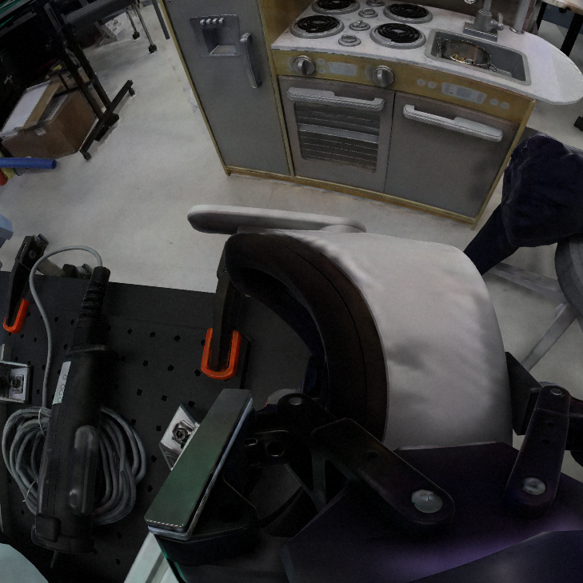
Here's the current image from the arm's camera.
How far back from the lens is the cabinet door at (449, 177)? Round it.

It's 93 cm away.

Find the depth of the navy jacket at (553, 185). Round it.

About 40 cm from the camera.

What's the z-distance of the black cylinder at (74, 506) from the camera? Round it.

Depth: 20 cm.

Would point (142, 286) be farther from the viewpoint than the fridge door at (220, 57)?

No

does the camera sit more than 10 cm from point (278, 577)

No

Depth to point (109, 177), please. Round it.

I'd say 143 cm.

Say whether point (11, 416) is located less than 12 cm from the camera that shot this.

No

For this image, determine the depth of point (428, 529). Round it.

6 cm from the camera.

